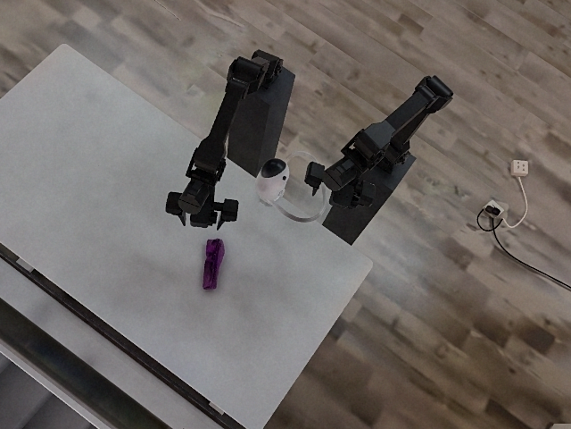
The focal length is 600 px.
> Can you tell how far the dark metal railing @ <6, 326> is from the camera?
1.40 metres
> quick q: the purple cloth @ <210, 267> under 0.9 metres from the cam? Return a boolean.
false
> If I'm looking through this camera, how far away is pixel <405, 294>?
2.62 metres
> Would you say pixel <275, 62> sits under 3 metres away from the camera? Return a boolean.
true
> Depth of pixel <532, 208> from the viewer?
2.85 metres
> What's the distance to pixel <559, 219> from the camera position?
2.85 metres
> Give me the depth of pixel <82, 286>.
1.69 metres
